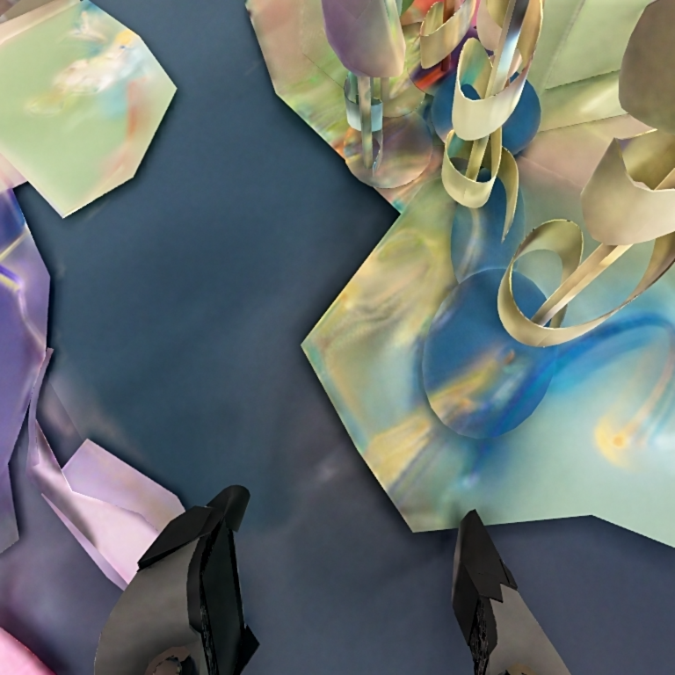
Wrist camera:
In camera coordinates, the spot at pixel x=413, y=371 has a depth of 13.2 cm.
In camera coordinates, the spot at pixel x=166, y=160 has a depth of 18.6 cm.
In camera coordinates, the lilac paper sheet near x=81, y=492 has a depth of 14.9 cm.
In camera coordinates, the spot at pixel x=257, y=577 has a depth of 13.1 cm.
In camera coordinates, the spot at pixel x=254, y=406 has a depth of 14.7 cm.
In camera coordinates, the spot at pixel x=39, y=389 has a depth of 16.4 cm.
